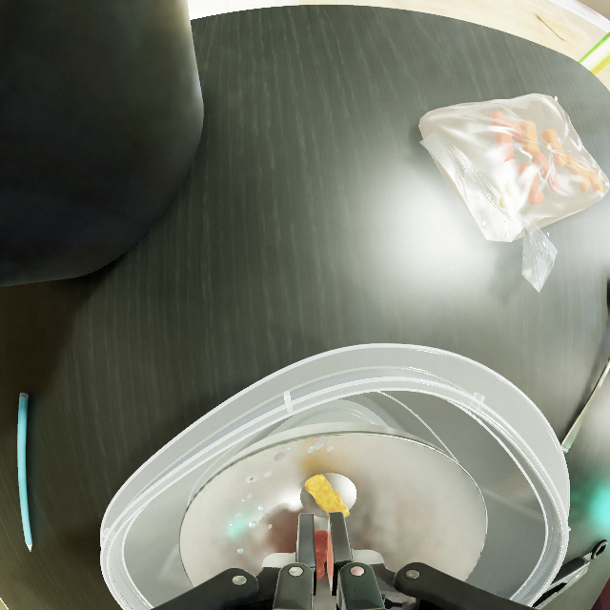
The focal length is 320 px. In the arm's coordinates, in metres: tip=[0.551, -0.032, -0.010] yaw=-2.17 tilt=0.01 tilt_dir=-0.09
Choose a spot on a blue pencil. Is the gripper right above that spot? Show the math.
Blue pencil: at (21, 461)
Going straight down, the gripper lands at: (318, 502)
Error right in the picture ≈ -0.215 m
Error up in the picture ≈ -0.010 m (measured parallel to the ground, though from here the point appears above the landing spot)
Picture right, in the arm's axes = (cos(yaw), sin(yaw)) = (cos(-2.17), sin(-2.17)) = (-0.564, -0.826)
Picture up, in the arm's axes = (-sin(yaw), cos(yaw)) = (0.826, -0.564)
Move = error right × picture right + error up × picture up = -0.215 × (-0.564, -0.826) + (-0.010) × (0.826, -0.564) = (0.113, 0.183) m
Goal = tip + move = (0.551, -0.032) + (0.113, 0.183) = (0.664, 0.151) m
Length of the move = √(0.113² + 0.183²) = 0.215 m
Lined up (within 0.02 m)? 0.215 ≥ 0.02, so no
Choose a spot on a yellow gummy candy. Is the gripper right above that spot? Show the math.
Yellow gummy candy: at (334, 502)
Going straight down, the gripper lands at: (318, 502)
Error right in the picture ≈ 0.007 m
Error up in the picture ≈ 0.005 m
Picture right, in the arm's axes = (cos(yaw), sin(yaw)) = (cos(-2.17), sin(-2.17)) = (-0.564, -0.826)
Picture up, in the arm's axes = (-sin(yaw), cos(yaw)) = (0.826, -0.564)
Move = error right × picture right + error up × picture up = 0.007 × (-0.564, -0.826) + 0.005 × (0.826, -0.564) = (0.000, -0.009) m
Goal = tip + move = (0.551, -0.032) + (0.000, -0.009) = (0.551, -0.041) m
Length of the move = √(0.000² + (-0.009)²) = 0.009 m
Lined up (within 0.02 m)? 0.009 < 0.02, so yes
